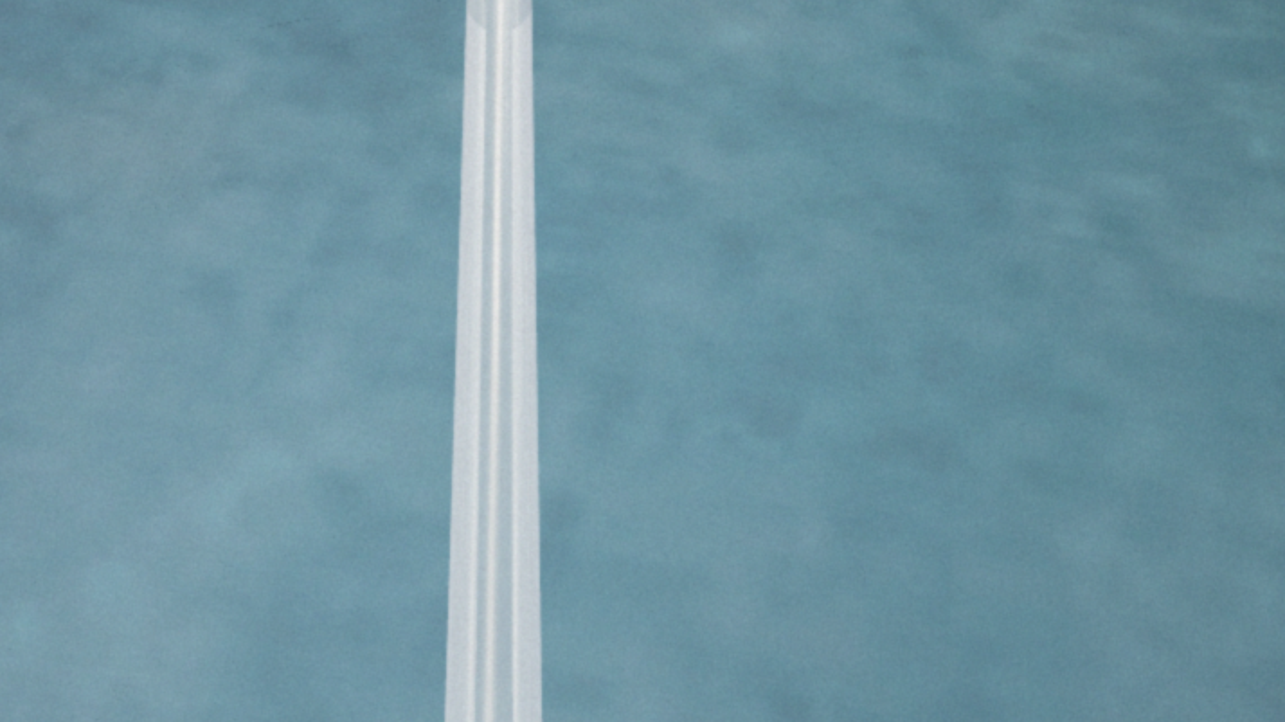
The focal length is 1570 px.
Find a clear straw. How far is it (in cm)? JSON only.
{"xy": [494, 211], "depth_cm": 22.2}
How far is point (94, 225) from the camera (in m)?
0.237
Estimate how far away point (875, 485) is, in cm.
20.4
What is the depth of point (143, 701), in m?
0.185
